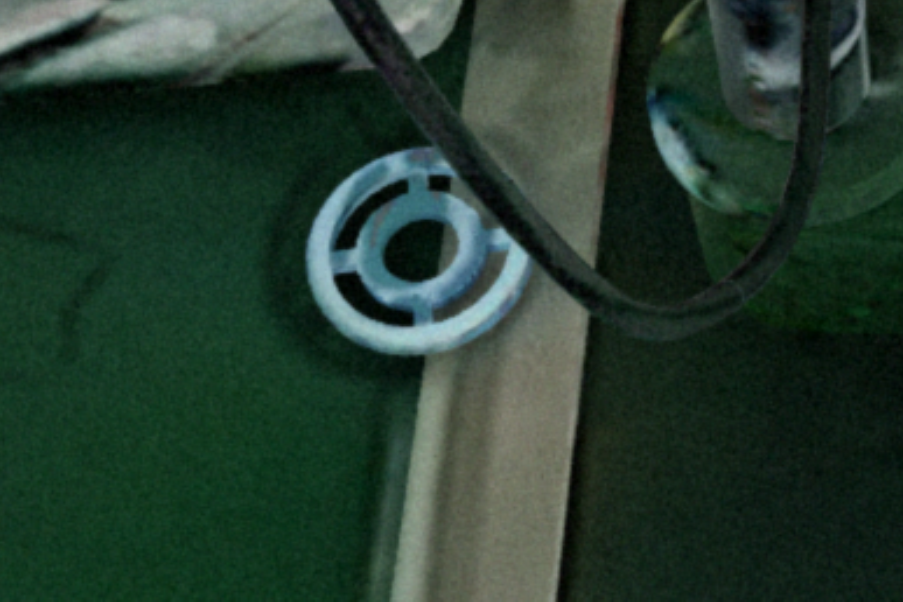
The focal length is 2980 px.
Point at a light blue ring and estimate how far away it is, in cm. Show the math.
Location: (416, 166)
Edges: (334, 326), (472, 207)
Size in the image = √((472 - 334)² + (326 - 207)²) = 182 px
Actual size ≈ 4.1 cm
Distance = focal length × actual size / size in the image = 2980 × 4.1 / 182 = 67.1 cm
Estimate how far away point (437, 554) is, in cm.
63.0
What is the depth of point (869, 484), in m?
0.625
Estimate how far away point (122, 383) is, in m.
0.676
